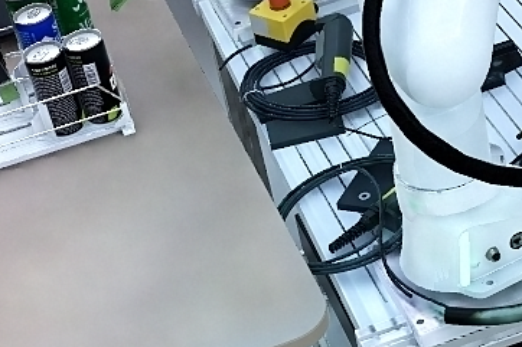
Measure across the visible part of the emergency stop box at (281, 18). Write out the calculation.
Real span ≈ 9.3 cm
Edge pixels: (259, 3), (308, 38)
Span in the image = √((308 - 259)² + (38 - 3)²) = 60 px
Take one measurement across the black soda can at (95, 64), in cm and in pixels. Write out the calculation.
Real span ≈ 5.2 cm
Edge pixels: (70, 72), (109, 60)
Span in the image = √((109 - 70)² + (72 - 60)²) = 41 px
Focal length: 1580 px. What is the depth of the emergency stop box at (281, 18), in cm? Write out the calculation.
Distance = focal length · real span / span in the image = 1580 · 9.3 / 60 = 244.9 cm
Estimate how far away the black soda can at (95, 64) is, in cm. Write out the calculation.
Distance = focal length · real span / span in the image = 1580 · 5.2 / 41 = 200.4 cm
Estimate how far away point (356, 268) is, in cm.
199.3
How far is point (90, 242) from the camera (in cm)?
190.3
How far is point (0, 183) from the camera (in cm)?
203.7
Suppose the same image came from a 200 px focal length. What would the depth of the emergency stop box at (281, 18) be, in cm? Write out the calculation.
Distance = focal length · real span / span in the image = 200 · 9.3 / 60 = 31.0 cm
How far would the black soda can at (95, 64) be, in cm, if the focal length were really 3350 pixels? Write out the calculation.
Distance = focal length · real span / span in the image = 3350 · 5.2 / 41 = 424.9 cm
